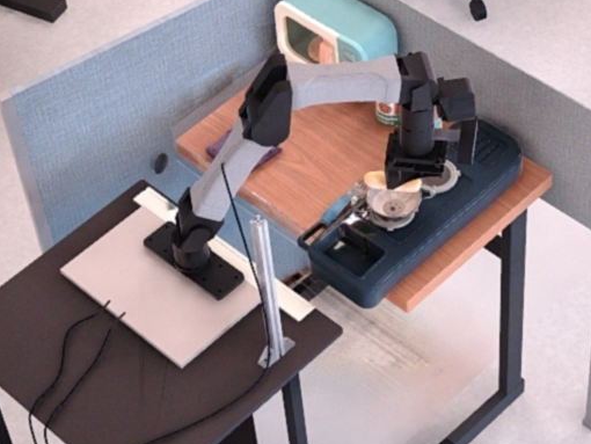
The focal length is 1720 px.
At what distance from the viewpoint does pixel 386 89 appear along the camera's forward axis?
277.1 centimetres

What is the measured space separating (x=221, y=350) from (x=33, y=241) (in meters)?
1.265

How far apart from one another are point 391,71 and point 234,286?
1.645 feet

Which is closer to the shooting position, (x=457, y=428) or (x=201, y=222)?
(x=201, y=222)

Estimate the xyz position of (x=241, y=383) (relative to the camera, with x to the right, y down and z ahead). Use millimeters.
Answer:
(-90, 270, 2889)

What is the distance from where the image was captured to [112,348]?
2.958 metres

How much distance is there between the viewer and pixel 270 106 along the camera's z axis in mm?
2737

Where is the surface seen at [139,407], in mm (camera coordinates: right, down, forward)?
(-260, 310, 2872)

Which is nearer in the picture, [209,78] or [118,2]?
[209,78]

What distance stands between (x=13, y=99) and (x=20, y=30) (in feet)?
5.003

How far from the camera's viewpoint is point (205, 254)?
3.018 meters

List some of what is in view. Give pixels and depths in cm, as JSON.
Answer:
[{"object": "silver metal pot", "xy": [374, 198], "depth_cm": 305.5}]

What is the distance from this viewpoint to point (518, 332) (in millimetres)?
3506

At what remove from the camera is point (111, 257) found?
3.080 meters

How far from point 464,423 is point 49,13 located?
1707 millimetres

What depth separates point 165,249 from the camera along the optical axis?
306.9cm

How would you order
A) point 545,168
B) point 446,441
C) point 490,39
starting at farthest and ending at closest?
point 490,39
point 446,441
point 545,168

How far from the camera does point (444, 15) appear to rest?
14.751ft
